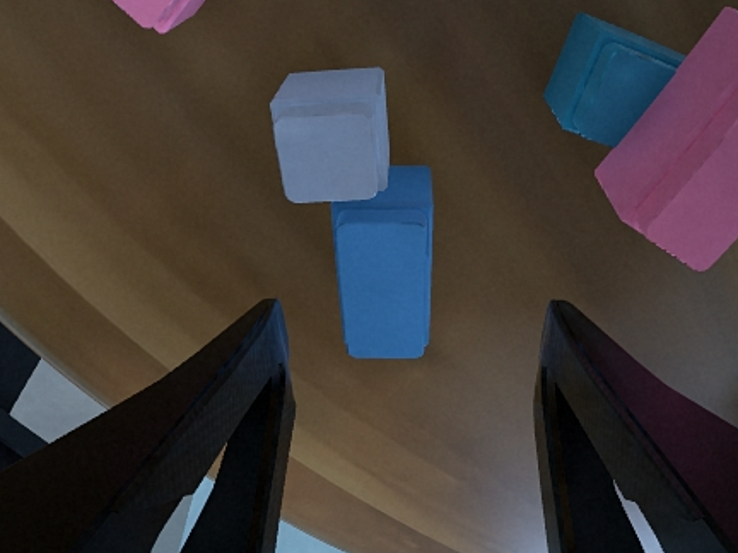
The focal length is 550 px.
- Please verify whether the lens is less than 0.062m from the blue toy block at (388, 253). Yes or no?
- no
- Quick check: how far is the turquoise toy block at (609, 96) from the blue toy block at (388, 253)? Round it.
- 0.05m
- What is the distance between the camera and the spot at (301, 156)? Round it.
- 0.10m
- what is distance of the turquoise toy block at (609, 96) to the camera
Round it.
- 0.08m
